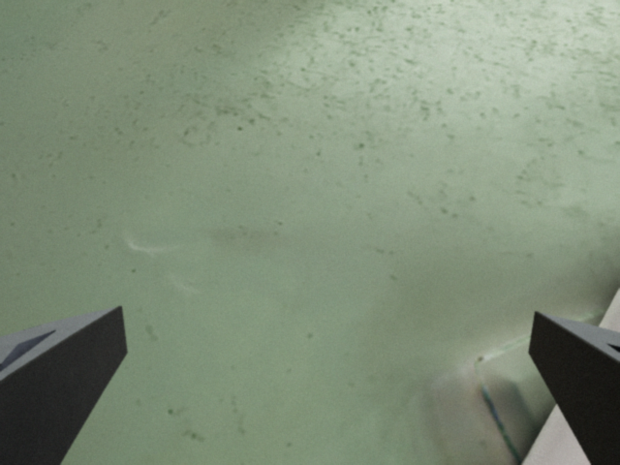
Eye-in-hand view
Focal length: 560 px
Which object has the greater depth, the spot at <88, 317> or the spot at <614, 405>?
the spot at <88, 317>
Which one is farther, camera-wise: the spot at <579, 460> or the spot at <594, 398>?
the spot at <579, 460>
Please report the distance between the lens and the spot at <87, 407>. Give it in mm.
108 millimeters
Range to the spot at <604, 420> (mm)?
95 millimeters
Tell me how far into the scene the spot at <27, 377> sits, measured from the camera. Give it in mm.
88 millimeters
